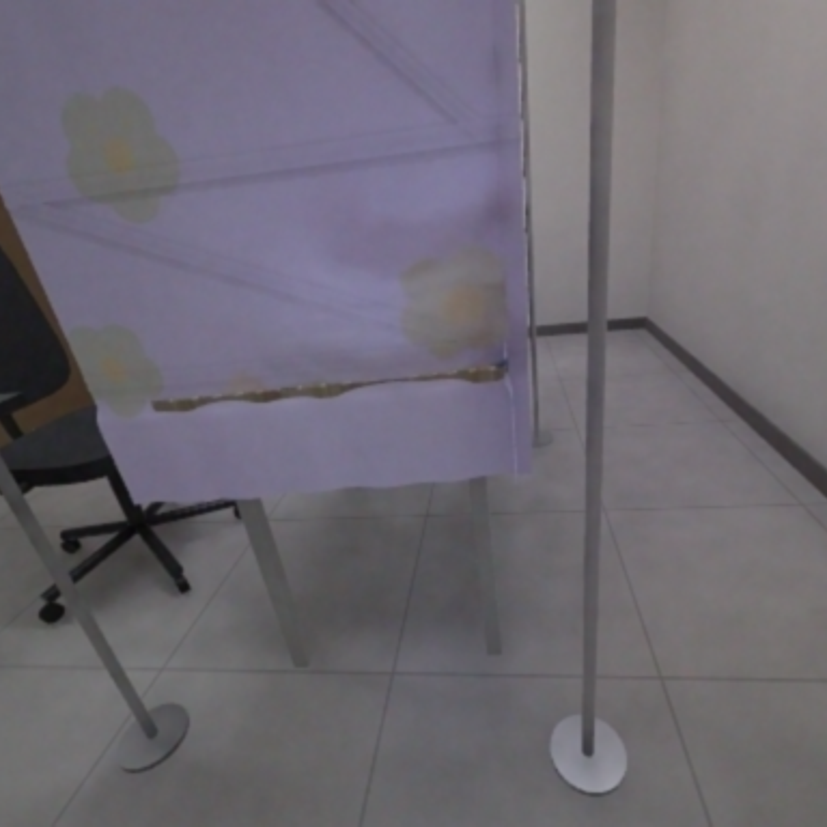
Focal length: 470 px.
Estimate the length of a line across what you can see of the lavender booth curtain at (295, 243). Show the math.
Real size ≈ 74.6 cm
Opposite edges: (28, 252), (524, 237)
Apparent size = √((524 - 28)² + (252 - 237)²) = 496 px
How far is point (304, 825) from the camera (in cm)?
85.7
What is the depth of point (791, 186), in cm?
160.5
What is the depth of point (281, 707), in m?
1.07
